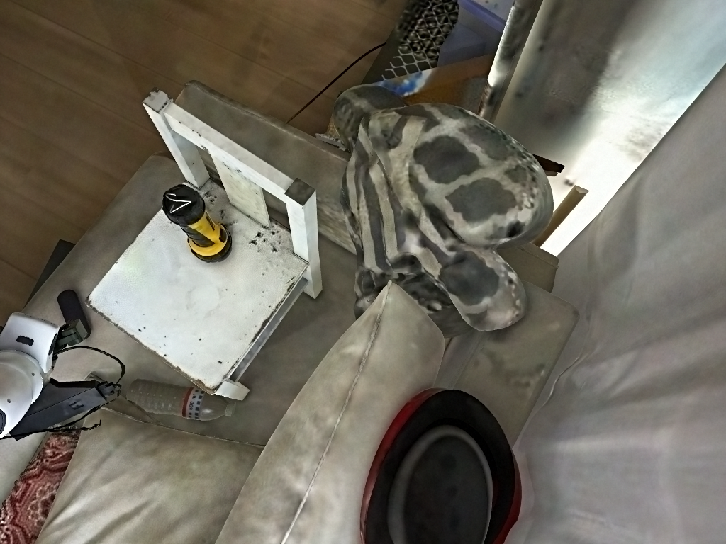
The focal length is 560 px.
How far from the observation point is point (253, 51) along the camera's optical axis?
1870 millimetres

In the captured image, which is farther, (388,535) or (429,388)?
(429,388)

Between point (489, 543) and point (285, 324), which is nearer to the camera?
point (489, 543)

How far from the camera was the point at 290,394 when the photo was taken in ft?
3.817

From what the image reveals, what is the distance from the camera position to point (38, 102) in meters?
1.811

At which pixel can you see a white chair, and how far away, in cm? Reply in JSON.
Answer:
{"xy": [213, 346], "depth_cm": 89.4}

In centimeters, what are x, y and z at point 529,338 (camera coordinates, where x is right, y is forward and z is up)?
(25.6, 85.8, -10.2)

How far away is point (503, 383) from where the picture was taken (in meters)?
0.837

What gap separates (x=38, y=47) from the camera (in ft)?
6.160

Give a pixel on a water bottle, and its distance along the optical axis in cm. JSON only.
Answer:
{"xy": [163, 397], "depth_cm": 109.3}

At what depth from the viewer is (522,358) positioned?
849 millimetres

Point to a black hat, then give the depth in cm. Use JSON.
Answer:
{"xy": [456, 479], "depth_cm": 65.2}

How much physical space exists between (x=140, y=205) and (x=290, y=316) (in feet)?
1.368

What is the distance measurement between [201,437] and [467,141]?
0.700 m

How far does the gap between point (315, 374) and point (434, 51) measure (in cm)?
137.3

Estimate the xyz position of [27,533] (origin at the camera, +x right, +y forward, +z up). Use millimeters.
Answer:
(-582, 966, -453)

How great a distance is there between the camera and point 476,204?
0.839 metres

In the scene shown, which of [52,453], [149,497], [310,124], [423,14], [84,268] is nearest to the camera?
[149,497]

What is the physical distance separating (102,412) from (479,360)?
0.690 m

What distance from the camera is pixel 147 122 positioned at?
1.788 m
